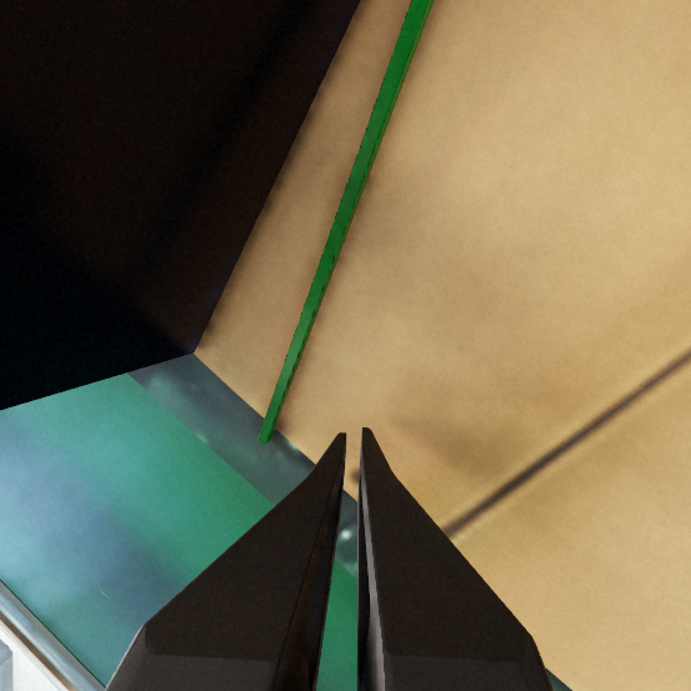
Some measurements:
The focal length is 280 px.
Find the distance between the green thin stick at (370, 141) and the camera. 9.7 centimetres.
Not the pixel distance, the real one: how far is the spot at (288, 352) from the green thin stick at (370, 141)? 8.9 centimetres.
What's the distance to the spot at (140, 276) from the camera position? 9.7 centimetres.
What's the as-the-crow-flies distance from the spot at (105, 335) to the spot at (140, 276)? 2.5 centimetres.
